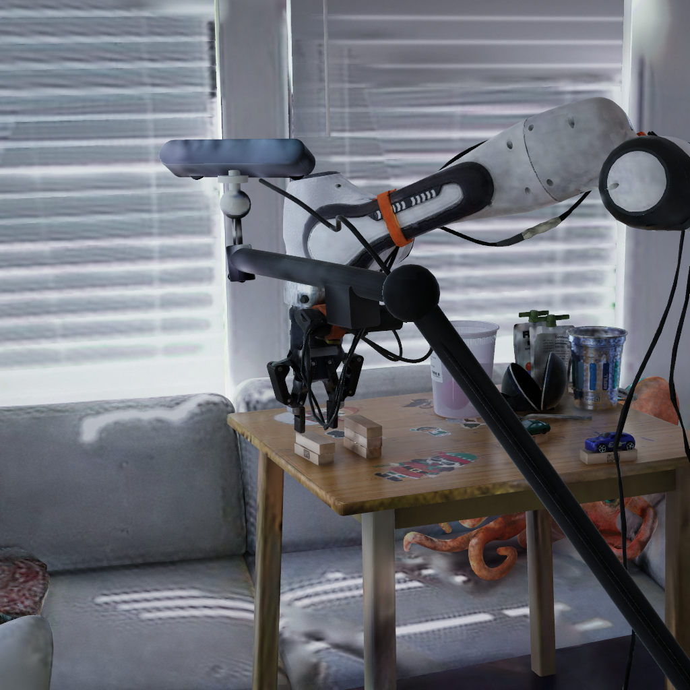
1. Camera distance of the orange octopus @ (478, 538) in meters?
2.74 m.
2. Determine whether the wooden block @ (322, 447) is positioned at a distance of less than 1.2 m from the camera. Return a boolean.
False
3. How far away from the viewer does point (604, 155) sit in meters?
1.50 m.
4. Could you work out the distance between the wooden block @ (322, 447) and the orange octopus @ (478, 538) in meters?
1.06 m.
